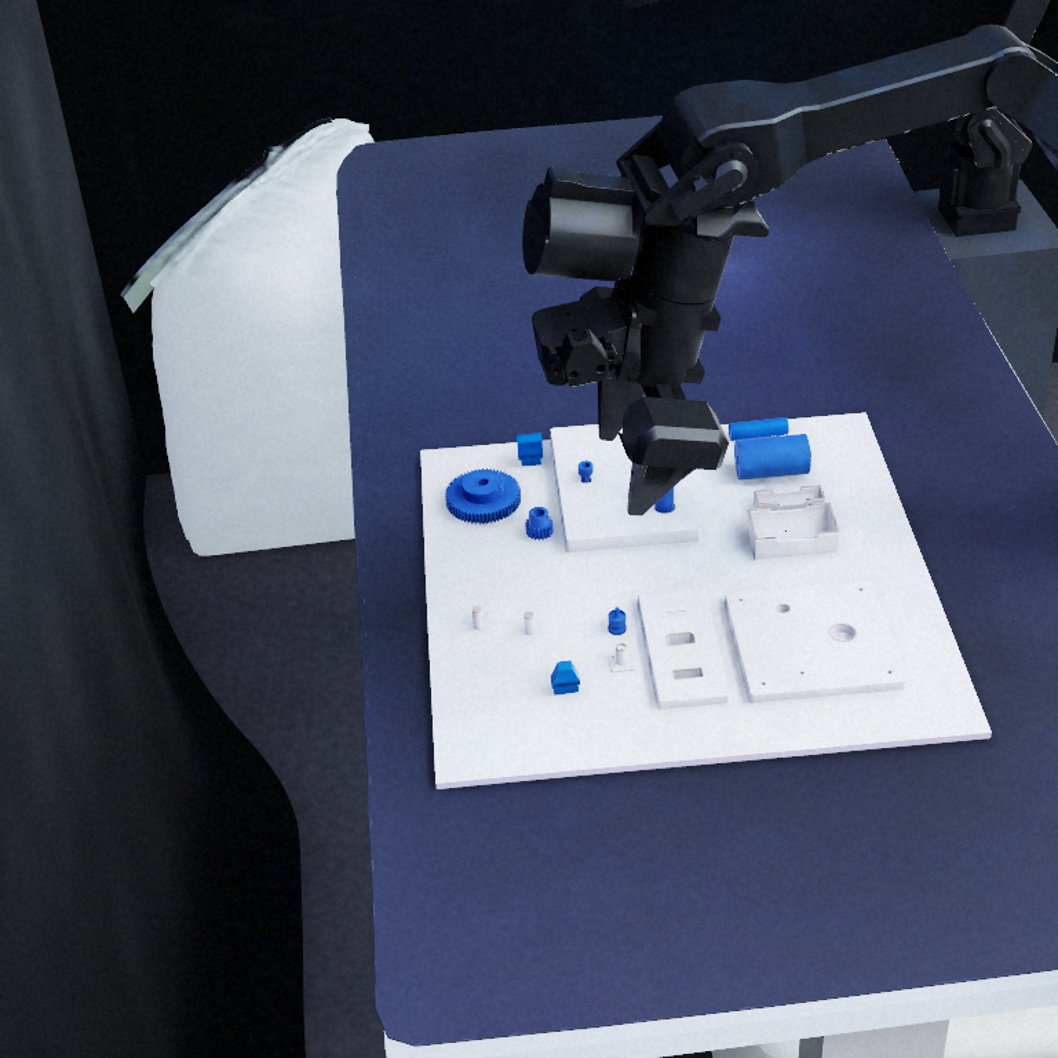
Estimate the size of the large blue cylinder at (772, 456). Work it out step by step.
Physical size ≈ 6.2 cm
Edge pixels: (734, 460), (811, 453)
Size in the image = √((811 − 734)² + (460 − 453)²) = 77 px
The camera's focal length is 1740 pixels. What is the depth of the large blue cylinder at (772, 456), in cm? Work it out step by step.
Distance = focal length × physical size / size in the image = 1740 × 6.2 / 77 = 140.1 cm
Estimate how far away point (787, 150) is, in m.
1.063
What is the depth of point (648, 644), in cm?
127.1
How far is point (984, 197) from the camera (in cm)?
170.9
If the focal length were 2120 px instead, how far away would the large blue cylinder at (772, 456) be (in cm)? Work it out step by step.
Distance = focal length × physical size / size in the image = 2120 × 6.2 / 77 = 170.7 cm
